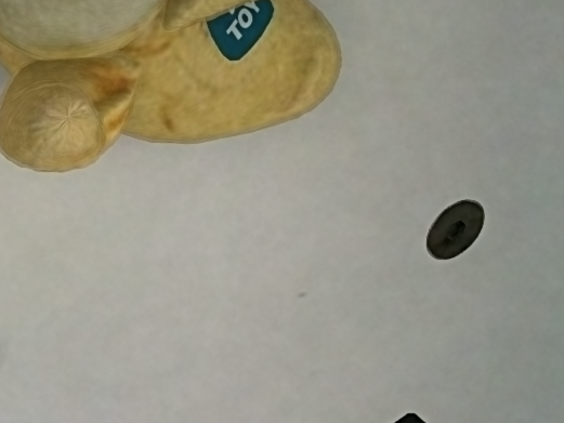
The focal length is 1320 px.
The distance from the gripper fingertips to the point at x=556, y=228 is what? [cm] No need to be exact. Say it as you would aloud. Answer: twenty-seven centimetres
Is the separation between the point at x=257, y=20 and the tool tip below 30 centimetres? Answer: yes
